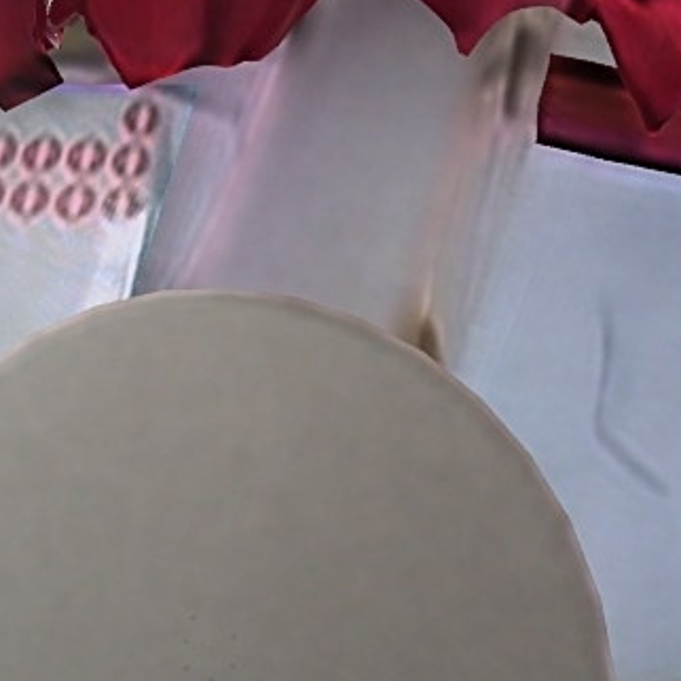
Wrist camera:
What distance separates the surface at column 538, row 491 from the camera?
Maybe 4 inches.

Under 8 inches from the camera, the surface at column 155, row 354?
Yes.

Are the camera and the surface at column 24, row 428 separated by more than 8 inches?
No.

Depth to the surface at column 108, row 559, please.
Close to 3 inches.

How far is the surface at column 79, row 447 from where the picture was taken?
I'd estimate 4 inches.

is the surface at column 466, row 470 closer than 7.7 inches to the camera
Yes.

